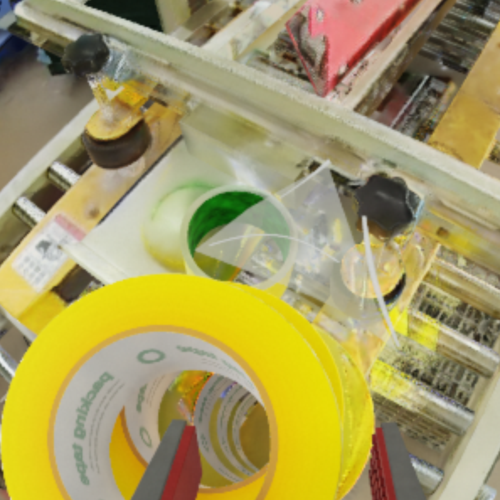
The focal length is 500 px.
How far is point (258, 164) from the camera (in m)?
0.39
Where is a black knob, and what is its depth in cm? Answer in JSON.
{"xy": [384, 218], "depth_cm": 30.9}
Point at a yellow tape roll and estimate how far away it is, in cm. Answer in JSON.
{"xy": [113, 322], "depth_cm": 16.7}
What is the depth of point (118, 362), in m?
0.18
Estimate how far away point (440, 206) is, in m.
0.35
